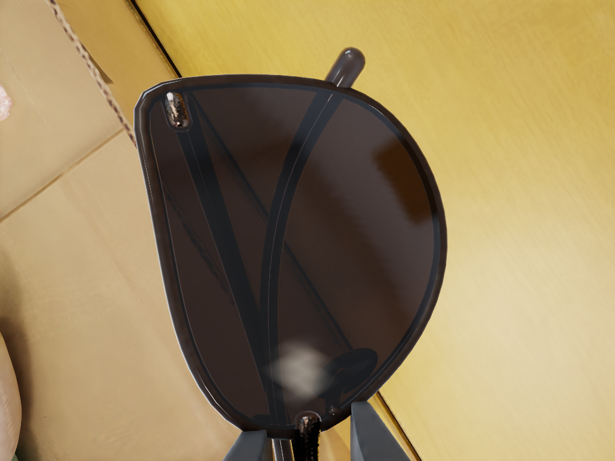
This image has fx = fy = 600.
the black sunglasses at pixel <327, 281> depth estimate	10.5 centimeters
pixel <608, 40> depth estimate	22.7 centimeters
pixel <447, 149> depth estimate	24.9 centimeters
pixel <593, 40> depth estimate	22.8 centimeters
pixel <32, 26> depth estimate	28.4 centimeters
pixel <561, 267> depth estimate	24.6 centimeters
